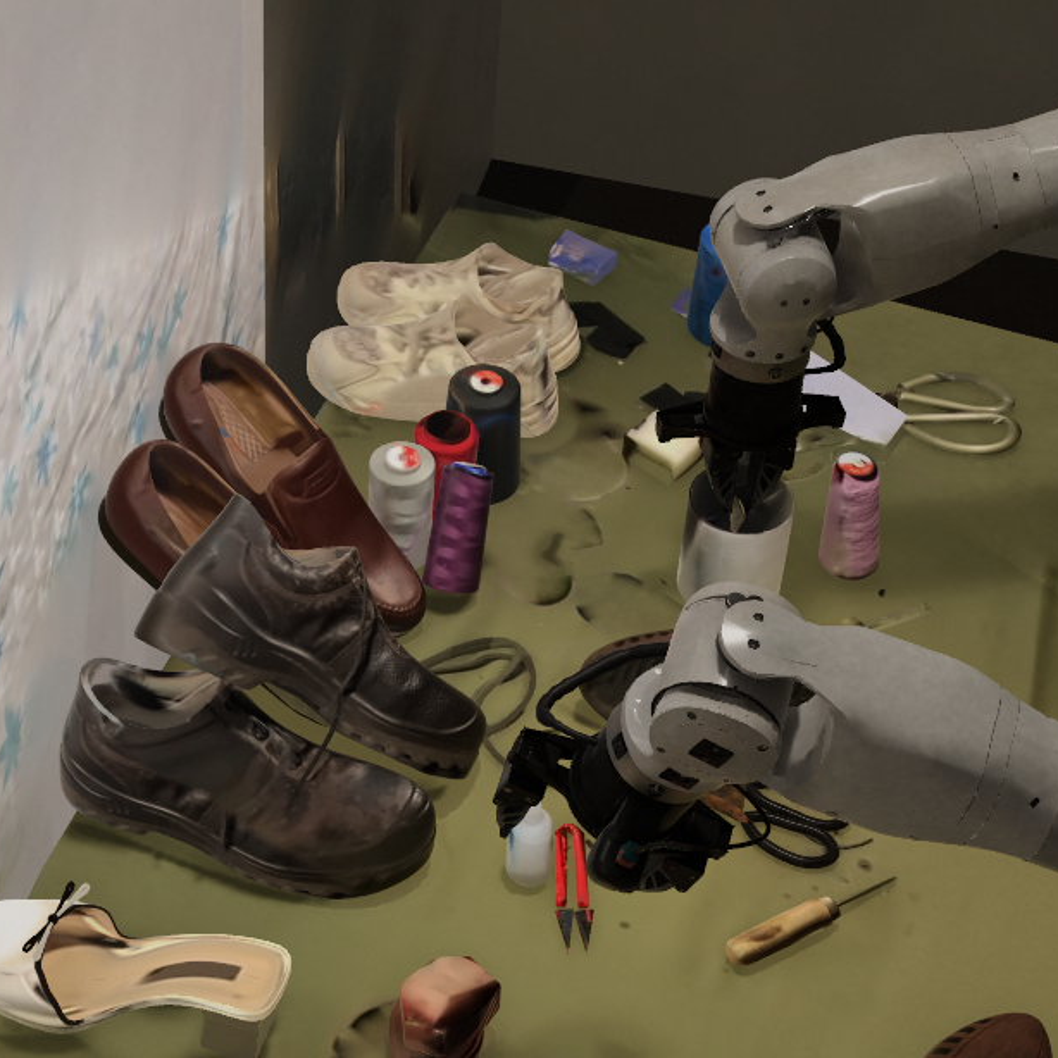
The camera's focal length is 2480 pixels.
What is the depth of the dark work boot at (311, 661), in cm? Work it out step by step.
Real size ≈ 24.0 cm
Endpoints: (195, 541), (418, 771)
Size in the image = sqrt((418 - 195)^2 + (771 - 541)^2) = 320 px
Depth = focal length * real size / size in the image = 2480 * 24.0 / 320 = 186.0 cm
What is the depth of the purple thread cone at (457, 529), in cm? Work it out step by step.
Real size ≈ 10.5 cm
Endpoints: (449, 592), (466, 463)
Size in the image = sqrt((466 - 449)^2 + (592 - 463)^2) = 130 px
Depth = focal length * real size / size in the image = 2480 * 10.5 / 130 = 200.3 cm
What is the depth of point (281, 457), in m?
2.034
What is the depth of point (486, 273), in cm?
228.5
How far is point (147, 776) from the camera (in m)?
1.798
